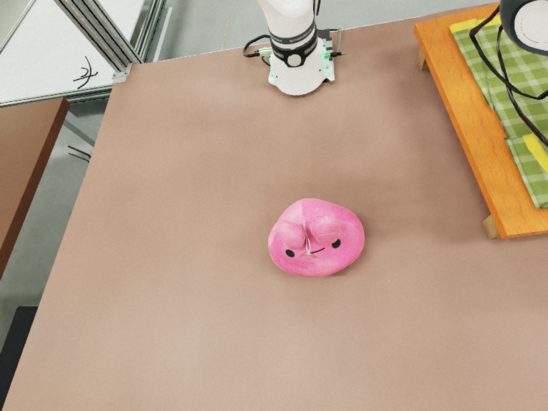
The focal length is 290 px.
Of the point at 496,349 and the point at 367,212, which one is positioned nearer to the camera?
the point at 496,349

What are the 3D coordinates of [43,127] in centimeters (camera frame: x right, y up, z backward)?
(-83.4, 28.3, -105.6)

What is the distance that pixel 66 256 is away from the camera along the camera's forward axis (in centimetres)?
80.3

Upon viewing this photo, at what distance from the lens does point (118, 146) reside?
3.054ft

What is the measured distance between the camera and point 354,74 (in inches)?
32.85

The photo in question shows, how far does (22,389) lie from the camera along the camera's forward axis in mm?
679

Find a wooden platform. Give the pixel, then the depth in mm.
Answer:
(509,188), 521 mm

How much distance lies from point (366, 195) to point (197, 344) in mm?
504

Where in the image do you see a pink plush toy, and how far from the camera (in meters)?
(308, 247), 0.525 meters

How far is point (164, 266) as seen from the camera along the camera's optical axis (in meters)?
0.724

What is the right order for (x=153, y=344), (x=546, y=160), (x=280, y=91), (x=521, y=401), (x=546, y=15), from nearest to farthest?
(x=546, y=15) < (x=521, y=401) < (x=546, y=160) < (x=153, y=344) < (x=280, y=91)

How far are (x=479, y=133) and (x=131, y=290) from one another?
847 millimetres

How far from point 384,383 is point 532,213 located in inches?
15.52

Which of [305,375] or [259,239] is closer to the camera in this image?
[305,375]

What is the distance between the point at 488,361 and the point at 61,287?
3.187 feet

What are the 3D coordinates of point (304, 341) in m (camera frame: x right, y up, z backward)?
(0.061, -0.274, -0.588)

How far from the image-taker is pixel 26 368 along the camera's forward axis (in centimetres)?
69.8

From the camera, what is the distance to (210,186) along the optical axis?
0.789 metres

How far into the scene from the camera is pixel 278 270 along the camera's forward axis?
65.7 centimetres
